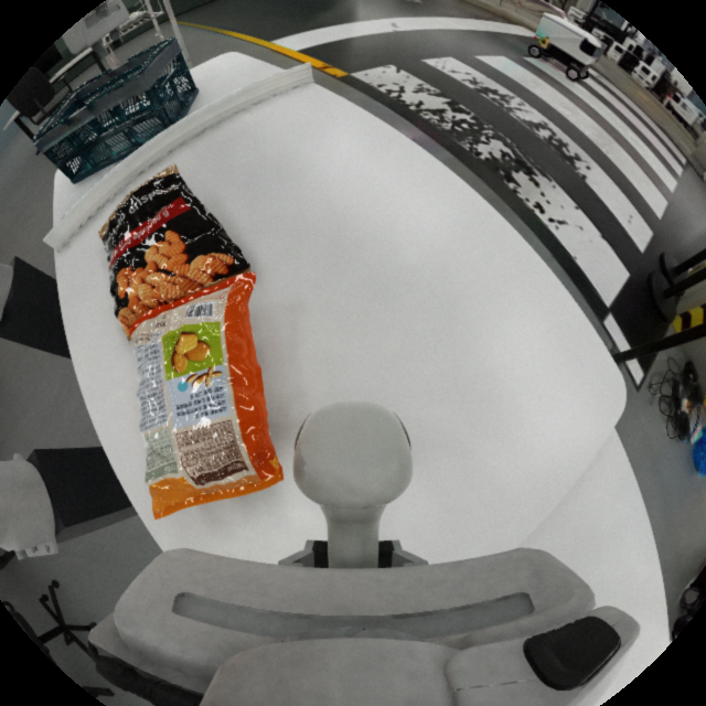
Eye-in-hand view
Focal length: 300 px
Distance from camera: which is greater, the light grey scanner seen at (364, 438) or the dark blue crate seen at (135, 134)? The dark blue crate
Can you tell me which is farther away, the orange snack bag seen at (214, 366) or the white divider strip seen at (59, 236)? The white divider strip
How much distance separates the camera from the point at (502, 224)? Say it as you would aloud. Thirty-three centimetres
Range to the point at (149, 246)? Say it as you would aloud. Twenty-seven centimetres
